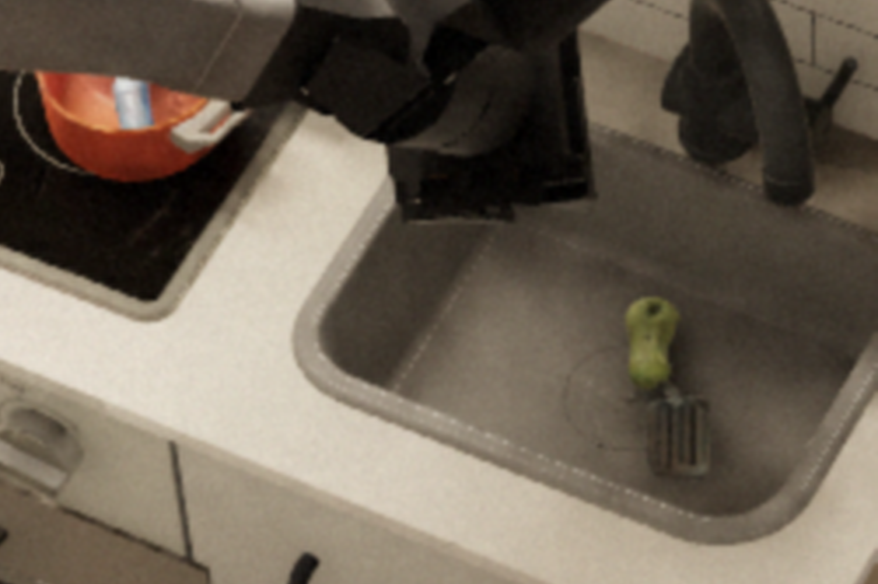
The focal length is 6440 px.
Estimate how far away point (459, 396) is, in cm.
275.9
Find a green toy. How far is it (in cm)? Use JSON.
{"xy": [645, 323], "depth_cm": 274.9}
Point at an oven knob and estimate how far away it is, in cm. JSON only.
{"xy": [33, 456], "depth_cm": 275.5}
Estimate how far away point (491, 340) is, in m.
2.776
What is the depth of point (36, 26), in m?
2.382
